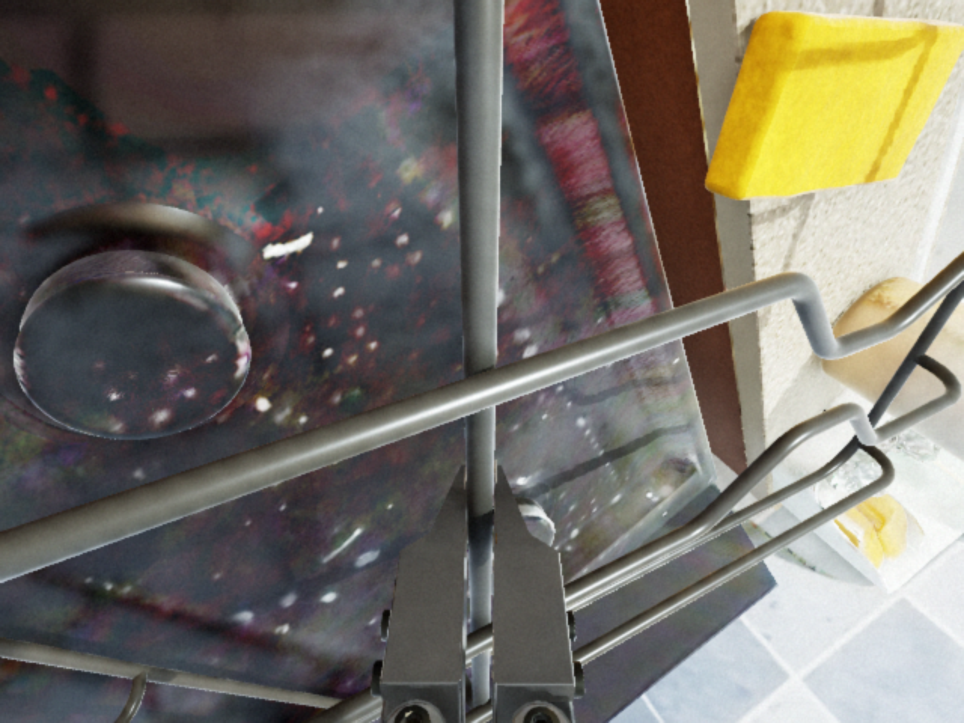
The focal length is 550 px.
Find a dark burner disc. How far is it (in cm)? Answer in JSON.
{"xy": [146, 338], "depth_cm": 16.1}
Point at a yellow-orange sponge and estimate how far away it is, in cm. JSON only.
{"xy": [836, 115], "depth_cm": 20.9}
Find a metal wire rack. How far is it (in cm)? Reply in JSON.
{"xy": [473, 166], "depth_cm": 7.0}
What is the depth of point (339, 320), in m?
0.217
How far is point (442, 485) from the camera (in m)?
0.307
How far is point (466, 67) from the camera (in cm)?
6.3
